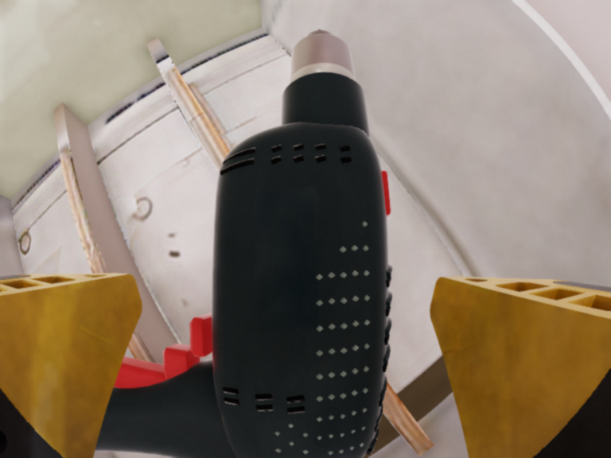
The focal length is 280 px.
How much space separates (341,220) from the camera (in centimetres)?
9.3

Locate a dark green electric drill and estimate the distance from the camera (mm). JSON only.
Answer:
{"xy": [274, 256], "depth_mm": 91}

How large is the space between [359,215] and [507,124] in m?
0.087

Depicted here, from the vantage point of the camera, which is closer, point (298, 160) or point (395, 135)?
point (298, 160)

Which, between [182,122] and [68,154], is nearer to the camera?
[68,154]

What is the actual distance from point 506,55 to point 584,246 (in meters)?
0.095

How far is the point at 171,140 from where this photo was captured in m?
0.206

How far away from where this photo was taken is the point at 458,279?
0.067 m

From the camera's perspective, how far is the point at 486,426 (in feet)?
0.140

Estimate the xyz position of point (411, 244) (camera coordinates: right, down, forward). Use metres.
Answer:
(0.081, 0.012, 0.201)

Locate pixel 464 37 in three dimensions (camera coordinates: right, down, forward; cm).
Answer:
(7.1, -8.6, 8.9)

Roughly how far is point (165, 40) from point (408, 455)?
1.247ft

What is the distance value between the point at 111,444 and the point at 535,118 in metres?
0.257

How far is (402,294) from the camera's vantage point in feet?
0.631

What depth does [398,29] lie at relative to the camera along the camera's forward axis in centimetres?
11.7

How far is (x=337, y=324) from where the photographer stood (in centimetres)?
8.7

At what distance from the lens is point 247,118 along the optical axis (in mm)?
214

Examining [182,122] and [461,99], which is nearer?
[461,99]
